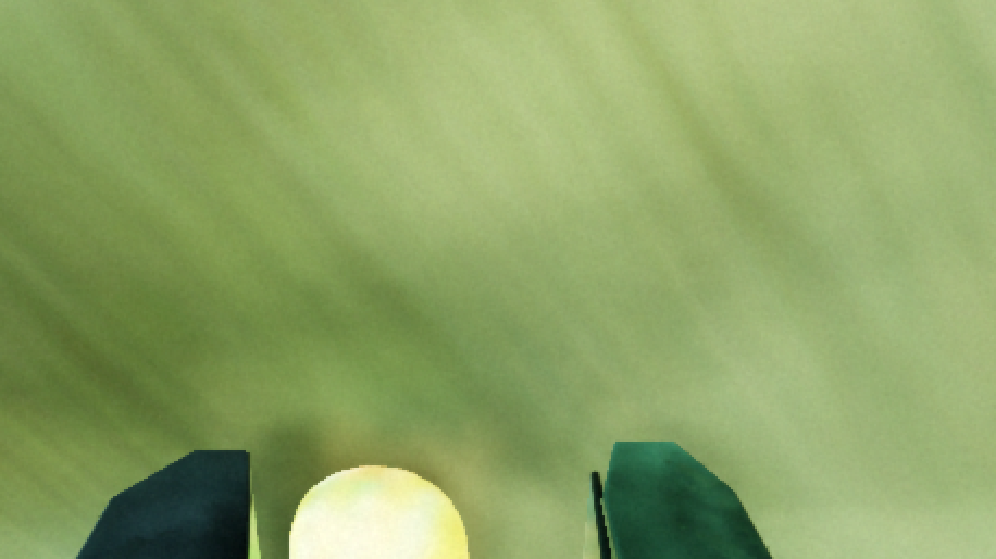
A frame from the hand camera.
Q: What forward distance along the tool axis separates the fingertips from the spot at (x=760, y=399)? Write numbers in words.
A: eight millimetres
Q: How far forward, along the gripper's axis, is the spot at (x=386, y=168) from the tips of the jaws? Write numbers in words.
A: twelve millimetres
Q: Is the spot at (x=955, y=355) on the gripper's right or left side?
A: right
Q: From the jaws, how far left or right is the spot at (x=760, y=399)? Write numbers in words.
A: thirty-three millimetres right
